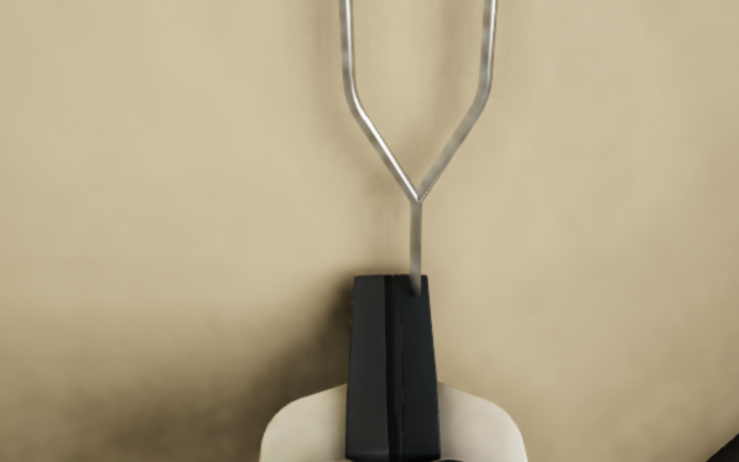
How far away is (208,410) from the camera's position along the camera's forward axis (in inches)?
4.63

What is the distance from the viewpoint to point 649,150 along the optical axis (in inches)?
3.19

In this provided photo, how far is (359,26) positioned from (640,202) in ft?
0.20

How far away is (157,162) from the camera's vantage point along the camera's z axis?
0.09 m

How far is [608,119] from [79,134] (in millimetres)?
92

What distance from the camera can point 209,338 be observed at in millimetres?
106

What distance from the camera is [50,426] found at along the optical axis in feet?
0.40

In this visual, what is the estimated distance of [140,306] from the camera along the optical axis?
10.2cm

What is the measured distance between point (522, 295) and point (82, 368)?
103mm

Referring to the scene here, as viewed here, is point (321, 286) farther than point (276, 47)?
Yes

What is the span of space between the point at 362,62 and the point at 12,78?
0.06m

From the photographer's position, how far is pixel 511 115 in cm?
7.9

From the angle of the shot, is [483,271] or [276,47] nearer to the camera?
[276,47]

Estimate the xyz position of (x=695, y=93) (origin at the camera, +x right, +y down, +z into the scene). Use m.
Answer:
(0.055, -0.023, 0.076)

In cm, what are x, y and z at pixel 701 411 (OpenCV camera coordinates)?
(8.4, 4.6, 11.4)

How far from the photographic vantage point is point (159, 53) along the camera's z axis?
7.6 centimetres

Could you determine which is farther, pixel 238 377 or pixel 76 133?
pixel 238 377

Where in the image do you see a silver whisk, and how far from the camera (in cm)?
(359, 115), 6.9 cm
